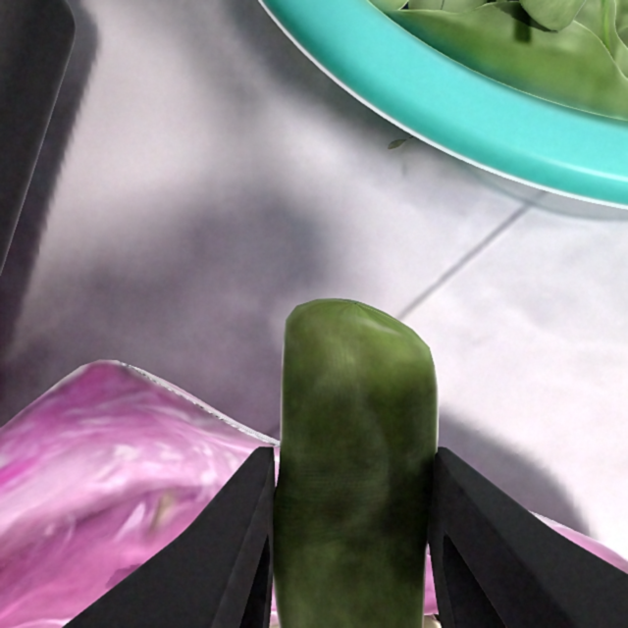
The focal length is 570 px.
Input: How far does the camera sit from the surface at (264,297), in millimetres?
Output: 359 mm.
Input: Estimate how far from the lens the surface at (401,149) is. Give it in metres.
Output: 0.359 m.
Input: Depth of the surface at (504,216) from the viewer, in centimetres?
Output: 34.6 cm.
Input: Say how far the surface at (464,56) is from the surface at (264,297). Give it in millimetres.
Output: 193 mm.
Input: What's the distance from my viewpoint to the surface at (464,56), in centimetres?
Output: 20.8 cm.
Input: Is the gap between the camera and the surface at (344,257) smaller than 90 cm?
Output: Yep.
